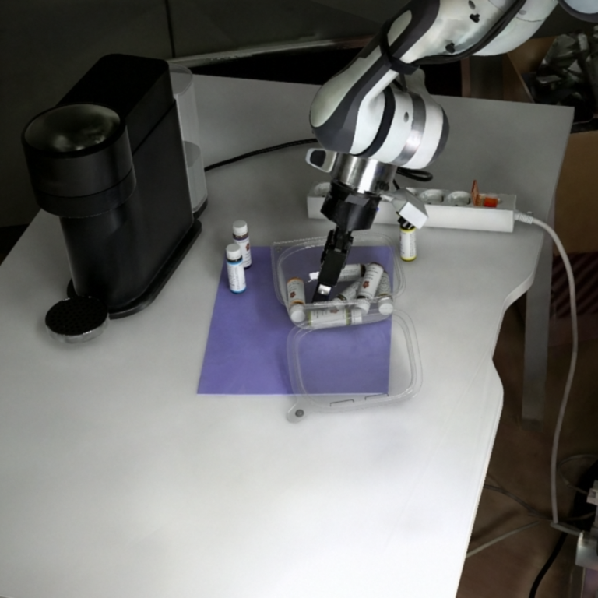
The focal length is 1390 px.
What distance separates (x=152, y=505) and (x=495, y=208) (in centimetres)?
72.4

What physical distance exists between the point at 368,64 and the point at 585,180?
122.4 cm

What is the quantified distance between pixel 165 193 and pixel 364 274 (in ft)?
1.048

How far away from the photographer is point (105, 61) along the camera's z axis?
2.016m

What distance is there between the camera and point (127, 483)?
1760mm

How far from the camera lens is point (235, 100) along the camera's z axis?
2477mm

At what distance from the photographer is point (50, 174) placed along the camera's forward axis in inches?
72.36

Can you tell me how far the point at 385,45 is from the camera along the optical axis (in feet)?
5.495

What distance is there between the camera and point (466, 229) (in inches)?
83.98

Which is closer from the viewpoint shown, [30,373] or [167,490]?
[167,490]

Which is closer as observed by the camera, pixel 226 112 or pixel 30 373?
pixel 30 373

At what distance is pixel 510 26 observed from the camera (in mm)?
1607

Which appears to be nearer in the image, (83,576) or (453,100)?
(83,576)

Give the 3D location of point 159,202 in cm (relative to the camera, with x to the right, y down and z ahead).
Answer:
(-20.5, -14.1, 203.5)

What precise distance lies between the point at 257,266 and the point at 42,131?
410 mm

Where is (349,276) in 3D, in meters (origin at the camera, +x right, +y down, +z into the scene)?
(0.073, -0.034, 2.030)

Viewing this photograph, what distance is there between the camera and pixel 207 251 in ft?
6.994
